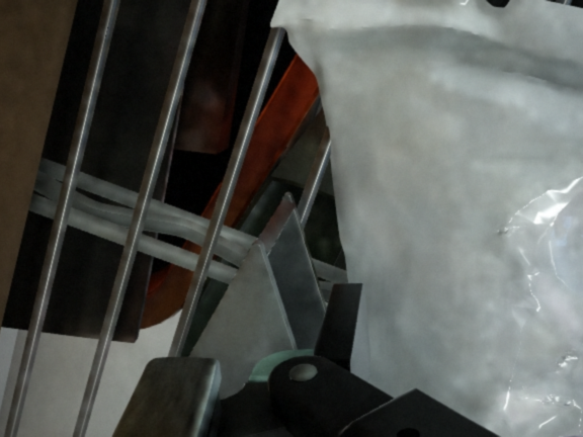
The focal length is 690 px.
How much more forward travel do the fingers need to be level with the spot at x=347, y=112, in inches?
0.3 inches
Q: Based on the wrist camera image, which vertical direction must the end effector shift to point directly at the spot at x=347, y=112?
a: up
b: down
a: up
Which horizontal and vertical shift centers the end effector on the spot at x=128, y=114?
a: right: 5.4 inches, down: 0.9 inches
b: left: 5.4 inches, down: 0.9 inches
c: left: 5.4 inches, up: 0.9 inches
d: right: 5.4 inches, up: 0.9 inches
c: left: 5.4 inches, up: 0.9 inches
